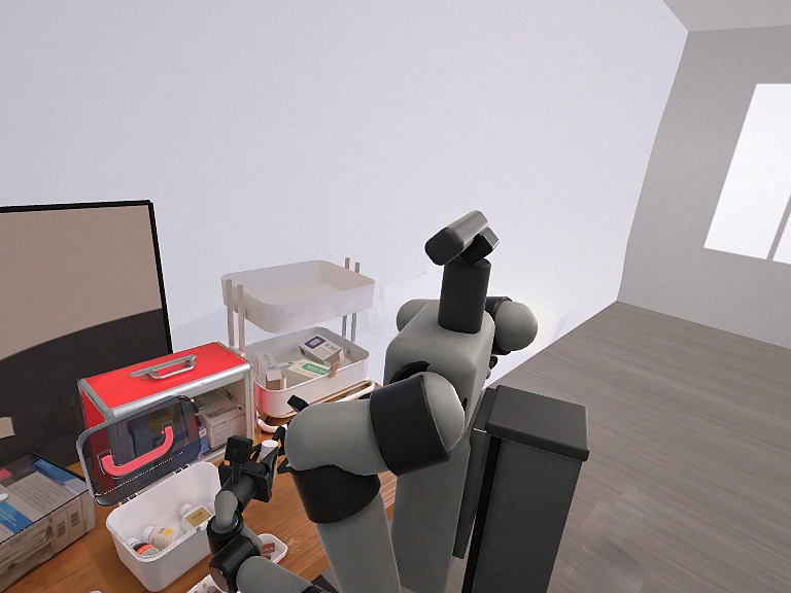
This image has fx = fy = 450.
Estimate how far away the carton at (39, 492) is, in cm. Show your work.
Real size ≈ 6.5 cm
Edges: (31, 505), (49, 478)
Size in pixels = sqrt((49 - 31)^2 + (505 - 478)^2) = 32 px
Depth = focal length * real size / size in pixels = 450 * 6.5 / 32 = 91.4 cm
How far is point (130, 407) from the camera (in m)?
0.949
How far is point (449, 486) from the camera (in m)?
0.588
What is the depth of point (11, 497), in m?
0.876
